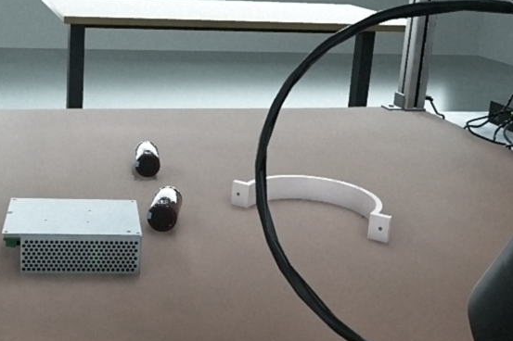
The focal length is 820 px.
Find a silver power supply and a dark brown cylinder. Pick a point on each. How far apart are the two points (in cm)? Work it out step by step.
Silver power supply: pixel (79, 238), depth ≈ 75.7 cm
Dark brown cylinder: pixel (157, 219), depth ≈ 87.6 cm
Difference across the image ≈ 6.8 cm
Depth difference = 87.6 − 75.7 = 11.9 cm
Total distance = √(difference across the image² + depth difference²) = √(6.8² + 11.9²) = 13.7 cm
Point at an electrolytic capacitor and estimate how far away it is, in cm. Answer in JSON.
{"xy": [142, 154], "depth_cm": 105.2}
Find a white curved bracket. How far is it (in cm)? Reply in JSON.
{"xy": [361, 199], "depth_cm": 97.1}
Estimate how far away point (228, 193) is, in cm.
102.0
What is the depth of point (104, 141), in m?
1.22
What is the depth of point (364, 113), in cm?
151.1
